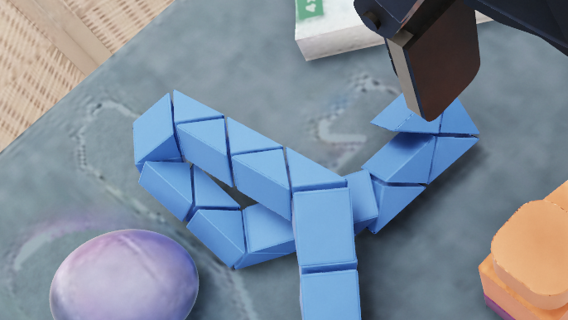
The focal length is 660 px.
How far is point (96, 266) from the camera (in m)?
0.295
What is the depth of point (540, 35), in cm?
10.7
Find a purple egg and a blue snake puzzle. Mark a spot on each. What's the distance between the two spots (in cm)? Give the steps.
Purple egg: at (89, 296), depth ≈ 29.1 cm
Blue snake puzzle: at (328, 220), depth ≈ 26.9 cm
Difference in the image plane ≈ 10.9 cm
Depth difference = 29.1 - 26.9 = 2.2 cm
Distance = sqrt(difference in the image plane^2 + depth difference^2) = sqrt(10.9^2 + 2.2^2) = 11.1 cm
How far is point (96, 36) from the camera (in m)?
1.198
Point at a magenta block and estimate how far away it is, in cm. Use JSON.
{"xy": [488, 300], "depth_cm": 26.9}
